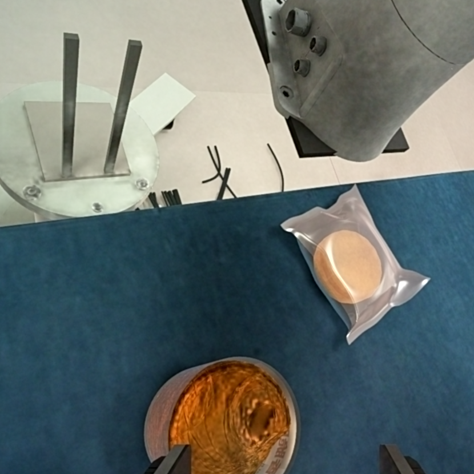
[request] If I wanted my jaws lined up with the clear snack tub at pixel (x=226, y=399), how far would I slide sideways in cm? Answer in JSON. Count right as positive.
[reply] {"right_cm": -3.6}
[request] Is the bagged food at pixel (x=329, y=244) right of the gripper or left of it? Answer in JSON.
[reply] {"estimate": "right"}
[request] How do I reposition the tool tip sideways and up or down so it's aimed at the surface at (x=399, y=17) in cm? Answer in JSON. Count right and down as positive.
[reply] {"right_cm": 9.1, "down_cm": -29.7}
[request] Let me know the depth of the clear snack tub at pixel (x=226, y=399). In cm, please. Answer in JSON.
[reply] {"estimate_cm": 23.0}
